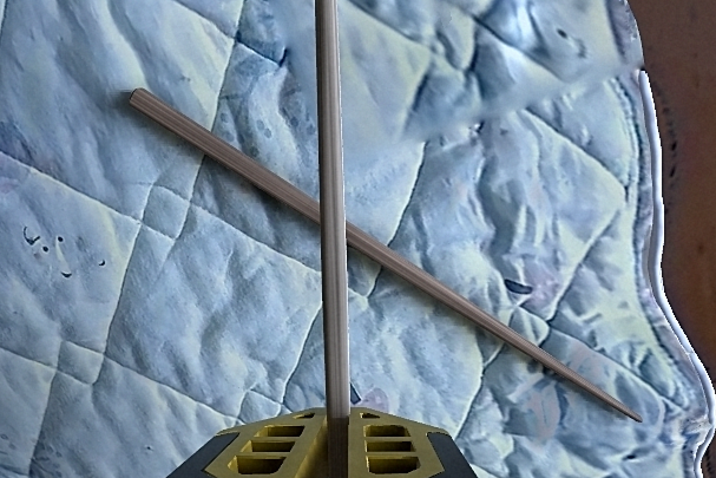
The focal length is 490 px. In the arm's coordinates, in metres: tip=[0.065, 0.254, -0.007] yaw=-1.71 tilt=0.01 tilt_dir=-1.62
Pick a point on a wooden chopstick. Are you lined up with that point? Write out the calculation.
Wooden chopstick: pixel (383, 255)
Spot straight below the gripper: (347, 342)
Error right in the image ~ 0.015 m
Error up in the image ~ 0.039 m
Image right, in the arm's axes = (cos(yaw), sin(yaw)) = (cos(-1.71), sin(-1.71)) = (-0.139, -0.990)
Image up, in the arm's axes = (-sin(yaw), cos(yaw)) = (0.990, -0.139)
Move = error right * image right + error up * image up = 0.015 * (-0.139, -0.990) + 0.039 * (0.990, -0.139) = (0.037, -0.020) m
Target = tip + move = (0.065, 0.254) + (0.037, -0.020) = (0.102, 0.234) m
Distance to move = sqrt(0.037**2 + (-0.020)**2) = 0.042 m
Lined up (within 0.02 m)? 0.042 >= 0.02, so no
